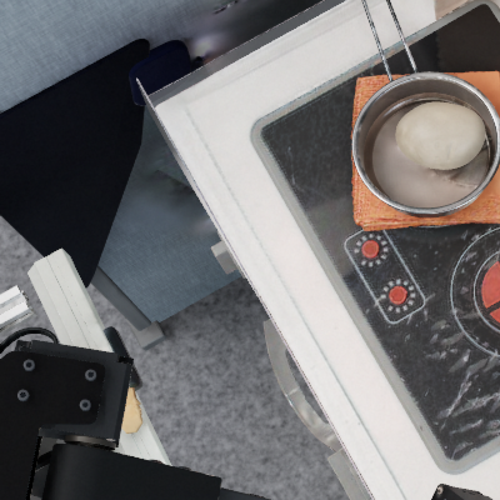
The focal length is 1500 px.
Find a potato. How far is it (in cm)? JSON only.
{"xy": [446, 133], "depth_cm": 97.2}
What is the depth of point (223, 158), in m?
1.030
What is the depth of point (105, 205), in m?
1.321
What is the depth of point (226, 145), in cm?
103.3
